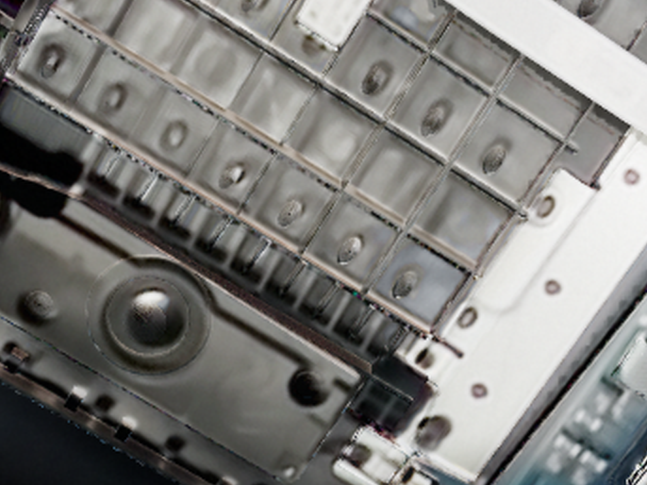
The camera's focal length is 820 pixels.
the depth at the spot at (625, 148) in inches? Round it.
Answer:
5 inches.
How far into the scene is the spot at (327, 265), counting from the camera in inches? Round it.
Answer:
5 inches.
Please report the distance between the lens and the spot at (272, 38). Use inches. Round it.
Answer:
5 inches.
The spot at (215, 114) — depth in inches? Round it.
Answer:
5 inches.
